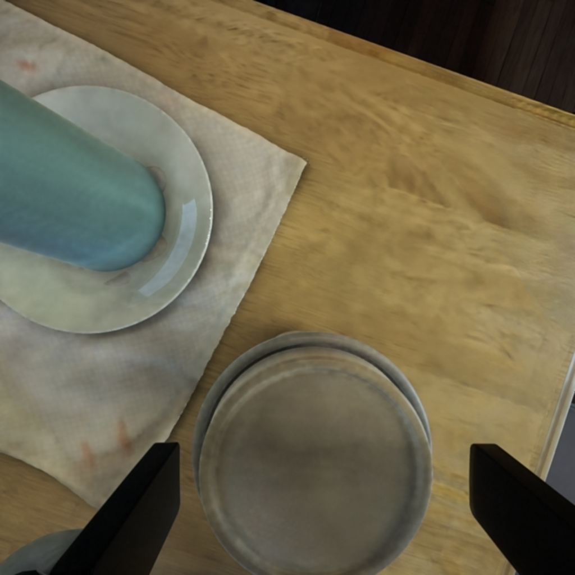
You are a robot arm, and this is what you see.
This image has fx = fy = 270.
[request] What's the distance from my viewpoint to pixel (322, 162)?
[reply] About 21.2 centimetres
[request] Compared with pixel (133, 346), is pixel (380, 476) farther from the camera? Answer yes or no.
[reply] No
[request] Pixel (312, 540) — depth?
[reply] About 9.1 centimetres
[request] For this image, is pixel (219, 358) less than 10 centimetres away from the camera? Answer yes or no.
[reply] No
[request] What distance separates pixel (81, 361) from the camera?
[reply] About 20.5 centimetres
[request] Does pixel (170, 481) lie beyond 3 centimetres of the camera? Answer yes or no.
[reply] Yes
